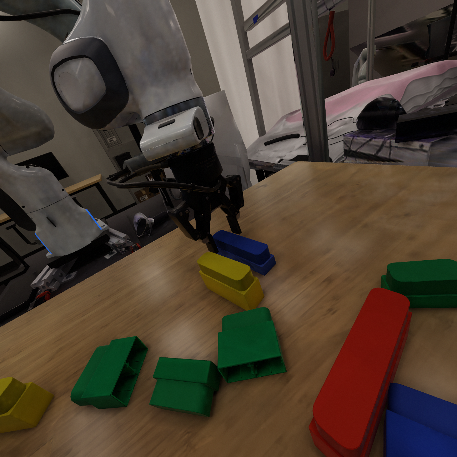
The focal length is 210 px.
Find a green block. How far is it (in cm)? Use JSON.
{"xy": [94, 389], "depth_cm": 22.2}
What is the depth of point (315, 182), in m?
0.541
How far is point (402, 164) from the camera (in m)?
0.548
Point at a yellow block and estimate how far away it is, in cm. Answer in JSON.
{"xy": [230, 282], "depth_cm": 26.9}
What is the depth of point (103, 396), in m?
0.214
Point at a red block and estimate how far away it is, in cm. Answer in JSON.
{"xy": [384, 311], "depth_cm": 17.0}
